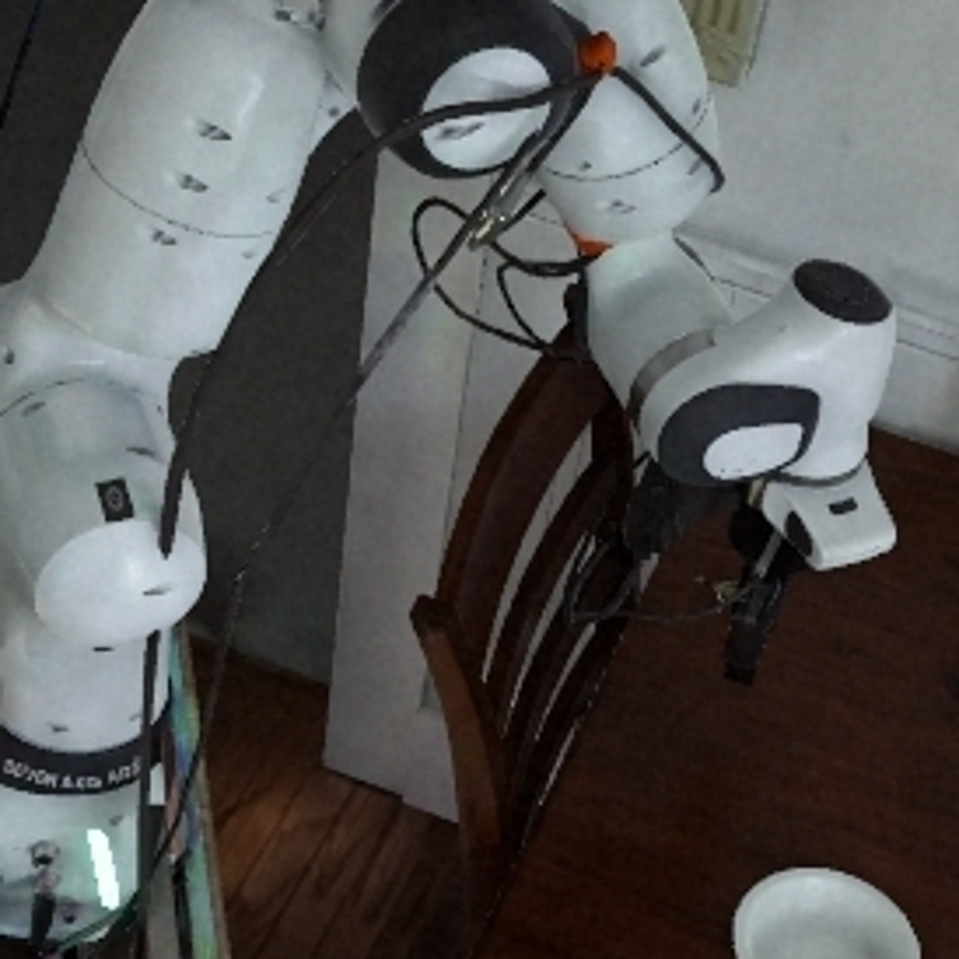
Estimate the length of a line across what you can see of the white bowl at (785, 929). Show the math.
Physical size ≈ 13.6 cm
Edges: (735, 946), (920, 946)
Size in pixels = 920 - 735 = 185 px
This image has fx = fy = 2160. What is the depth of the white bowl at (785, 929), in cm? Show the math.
Distance from the camera = focal length · physical size / size in pixels = 2160 · 13.6 / 185 = 158.8 cm
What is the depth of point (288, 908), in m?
2.451
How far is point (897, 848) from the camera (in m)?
1.653
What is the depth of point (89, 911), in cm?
141.2
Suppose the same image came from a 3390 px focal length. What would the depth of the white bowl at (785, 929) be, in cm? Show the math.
Distance from the camera = focal length · physical size / size in pixels = 3390 · 13.6 / 185 = 249.2 cm
